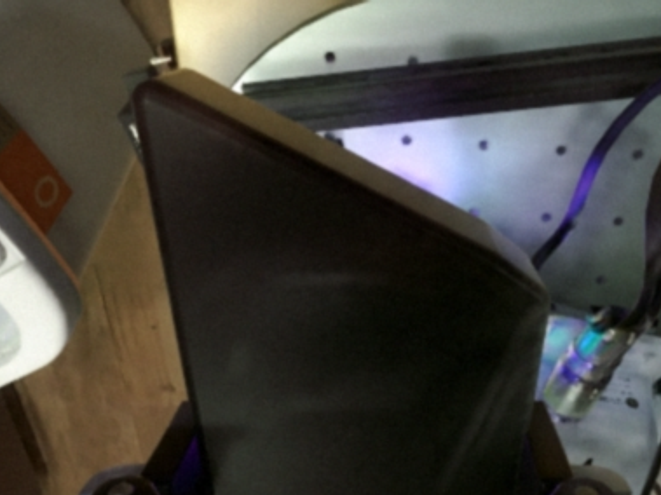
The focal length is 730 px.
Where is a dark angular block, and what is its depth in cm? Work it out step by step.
Pixel: (297, 248)
Edge pixels: (179, 352), (542, 282)
Size in pixels = √((542 − 179)² + (352 − 282)²) = 370 px
Real size ≈ 7.8 cm
Depth = focal length × real size / size in pixels = 730 × 7.8 / 370 = 15.4 cm
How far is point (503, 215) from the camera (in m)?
0.399
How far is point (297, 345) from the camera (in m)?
0.154
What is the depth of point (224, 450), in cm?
16.4
